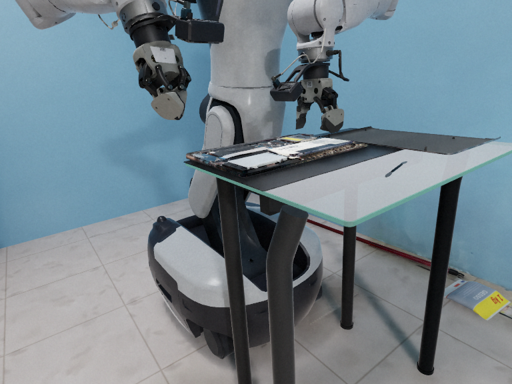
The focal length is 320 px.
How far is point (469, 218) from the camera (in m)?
1.471
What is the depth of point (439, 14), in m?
1.369
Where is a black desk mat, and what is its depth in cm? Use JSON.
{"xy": [291, 175], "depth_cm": 60.1}
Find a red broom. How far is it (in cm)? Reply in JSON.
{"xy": [381, 246], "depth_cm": 179.2}
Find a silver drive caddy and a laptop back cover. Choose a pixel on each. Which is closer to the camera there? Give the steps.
Silver drive caddy: pixel (267, 157), depth ≈ 68.4 cm
Laptop back cover: pixel (441, 144), depth ≈ 76.6 cm
Compare the depths: 68.4 < 76.6
Closer: silver drive caddy
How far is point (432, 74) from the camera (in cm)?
144.7
